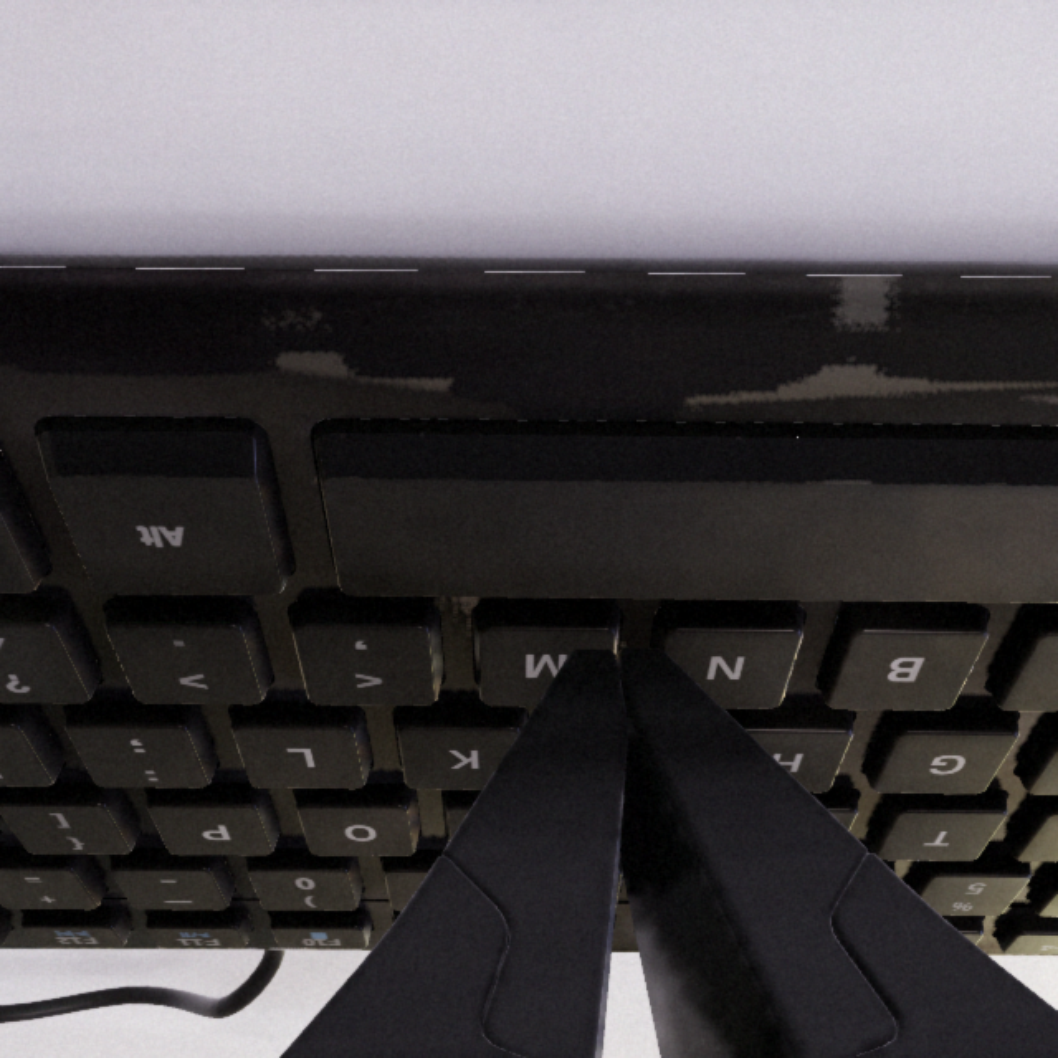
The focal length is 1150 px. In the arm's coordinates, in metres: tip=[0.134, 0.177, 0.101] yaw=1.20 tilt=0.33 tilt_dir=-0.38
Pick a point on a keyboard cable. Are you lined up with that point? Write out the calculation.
Keyboard cable: pixel (167, 999)
Going straight down, the gripper lands at: (613, 595)
Error right in the image ≈ -0.091 m
Error up in the image ≈ -0.183 m
Image right, in the arm's axes = (cos(yaw), sin(yaw)) = (cos(1.20), sin(1.20)) = (0.362, 0.932)
Image up, in the arm's axes = (-sin(yaw), cos(yaw)) = (-0.932, 0.362)
Move = error right × image right + error up × image up = -0.091 × (0.362, 0.932) + (-0.183) × (-0.932, 0.362) = (0.138, -0.151) m
Target = tip + move = (0.134, 0.177) + (0.138, -0.151) = (0.272, 0.026) m
Length of the move = √(0.138² + (-0.151)²) = 0.205 m
Lined up (within 0.02 m)? 0.205 ≥ 0.02, so no
